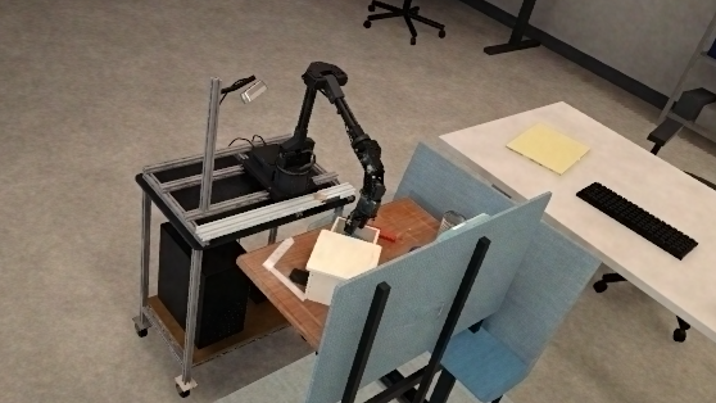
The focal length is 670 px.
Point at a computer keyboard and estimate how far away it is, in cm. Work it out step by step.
Location: (673, 245)
Opposite edges: (586, 187), (690, 251)
Apparent span = sqrt((690 - 586)^2 + (251 - 187)^2) = 122 px
Actual span: about 35.5 cm
Depth = focal length * actual span / apparent span = 670 * 35.5 / 122 = 195.0 cm
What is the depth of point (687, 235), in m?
2.01
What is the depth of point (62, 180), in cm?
276.9
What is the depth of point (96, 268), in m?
2.41
